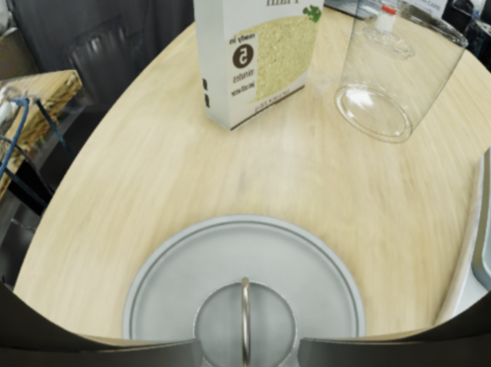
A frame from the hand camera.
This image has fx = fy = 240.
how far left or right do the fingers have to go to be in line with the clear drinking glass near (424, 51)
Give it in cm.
That's 10.4cm right.
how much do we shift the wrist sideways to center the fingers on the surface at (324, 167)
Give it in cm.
Around 5.1cm right.
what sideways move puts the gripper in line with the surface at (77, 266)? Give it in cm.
10.0cm left to line up with the surface at (77, 266).
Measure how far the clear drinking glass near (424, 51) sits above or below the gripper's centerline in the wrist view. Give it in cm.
A correction of 14.0cm up.
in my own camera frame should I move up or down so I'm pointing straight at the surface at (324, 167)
The answer is up.
